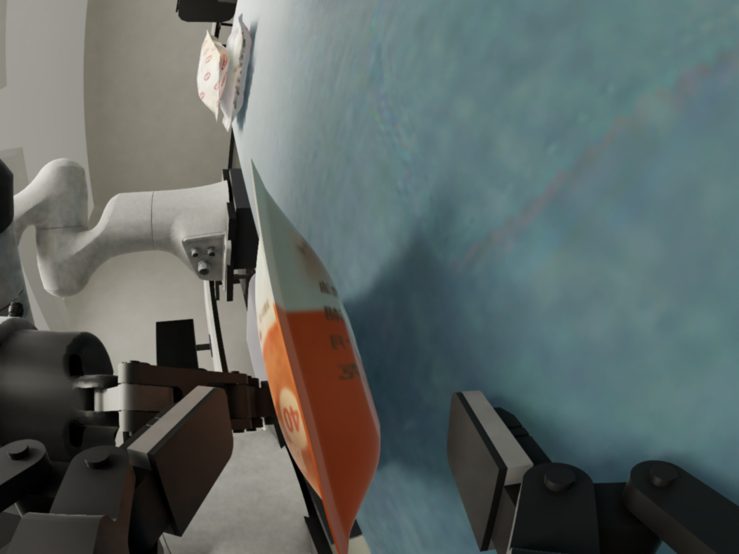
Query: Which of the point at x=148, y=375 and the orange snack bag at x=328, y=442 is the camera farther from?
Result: point at x=148, y=375
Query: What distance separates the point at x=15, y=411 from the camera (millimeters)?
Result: 95
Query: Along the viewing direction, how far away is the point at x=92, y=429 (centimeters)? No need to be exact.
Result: 12
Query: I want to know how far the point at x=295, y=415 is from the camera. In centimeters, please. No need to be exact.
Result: 8
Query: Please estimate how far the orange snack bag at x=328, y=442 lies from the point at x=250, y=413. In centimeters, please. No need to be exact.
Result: 8
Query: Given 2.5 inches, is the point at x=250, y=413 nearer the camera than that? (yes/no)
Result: No.
